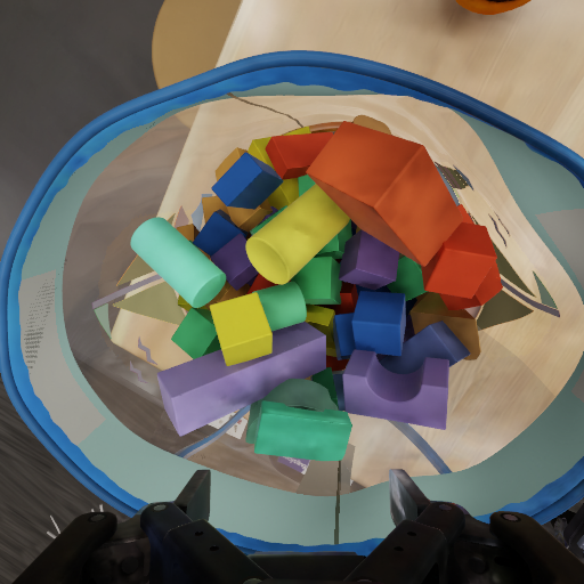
the green cylinder located at x=164, y=256 max extent = 0.080 m
required jaw opening for the green cylinder located at x=164, y=256 = 0.035 m
the green cylinder located at x=164, y=256 depth estimate = 0.290 m
the green rectangular block located at x=290, y=440 - width = 0.035 m
estimated depth of the green rectangular block located at x=290, y=440 = 0.272 m
